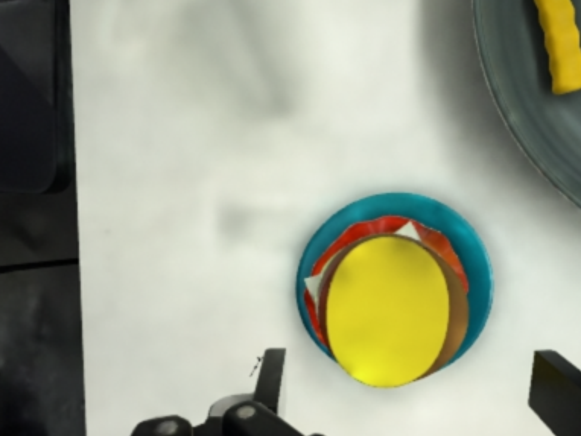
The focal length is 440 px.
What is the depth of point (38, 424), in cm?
114.9
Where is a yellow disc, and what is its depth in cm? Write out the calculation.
Location: (391, 350)
Edges: (387, 237), (387, 387)
Size in the image = 387 − 237 = 150 px
Physical size ≈ 7.0 cm
Distance from the camera = focal length × physical size / size in the image = 440 × 7.0 / 150 = 20.5 cm
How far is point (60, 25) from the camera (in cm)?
29.2
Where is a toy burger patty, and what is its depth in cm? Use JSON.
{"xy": [455, 303], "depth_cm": 19.2}
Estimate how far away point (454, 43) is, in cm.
21.6
